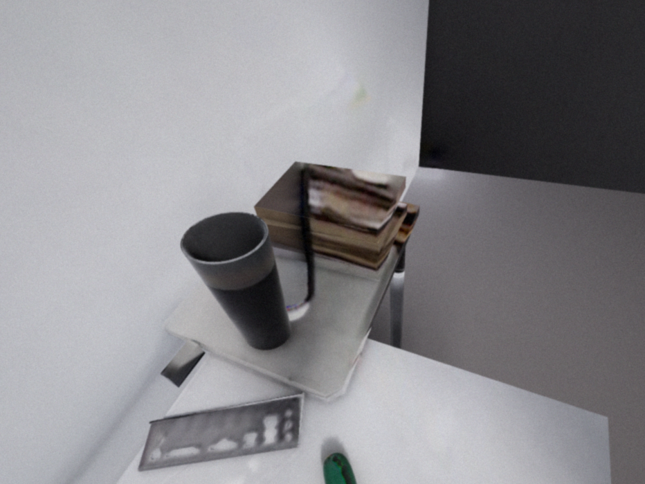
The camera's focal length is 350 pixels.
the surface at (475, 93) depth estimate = 1.587 m
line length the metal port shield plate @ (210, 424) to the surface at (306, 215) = 0.262 m
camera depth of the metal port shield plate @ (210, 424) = 0.371 m
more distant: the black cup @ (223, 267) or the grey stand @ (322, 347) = The grey stand
